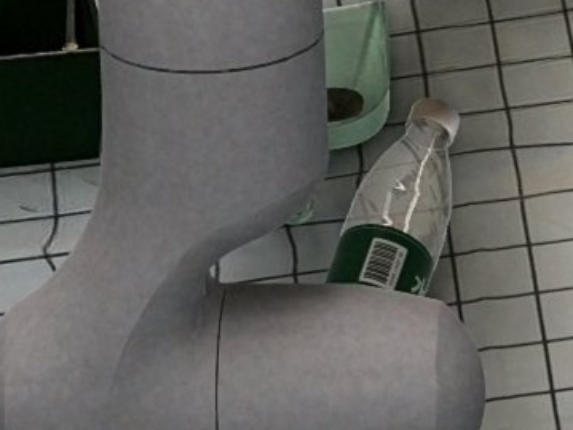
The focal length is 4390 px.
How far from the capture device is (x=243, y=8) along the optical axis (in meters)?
2.087

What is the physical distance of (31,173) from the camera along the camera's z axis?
2.784 meters

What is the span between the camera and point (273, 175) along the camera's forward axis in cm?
212.4

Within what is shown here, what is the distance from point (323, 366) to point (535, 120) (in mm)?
643

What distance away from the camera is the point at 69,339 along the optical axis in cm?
217.2

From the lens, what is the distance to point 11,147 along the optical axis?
9.095ft

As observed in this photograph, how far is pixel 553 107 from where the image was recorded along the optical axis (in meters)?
2.783

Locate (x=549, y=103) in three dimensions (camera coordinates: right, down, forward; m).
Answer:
(0.167, -0.071, 2.785)

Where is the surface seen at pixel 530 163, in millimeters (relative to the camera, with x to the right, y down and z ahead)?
(153, -32, 2753)

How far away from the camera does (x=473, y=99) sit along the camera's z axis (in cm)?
279.2

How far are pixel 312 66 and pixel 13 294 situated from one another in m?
0.635

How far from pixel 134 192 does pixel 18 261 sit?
61.1 cm

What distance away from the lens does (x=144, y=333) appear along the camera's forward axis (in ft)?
7.068

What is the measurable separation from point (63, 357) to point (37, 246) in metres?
0.574
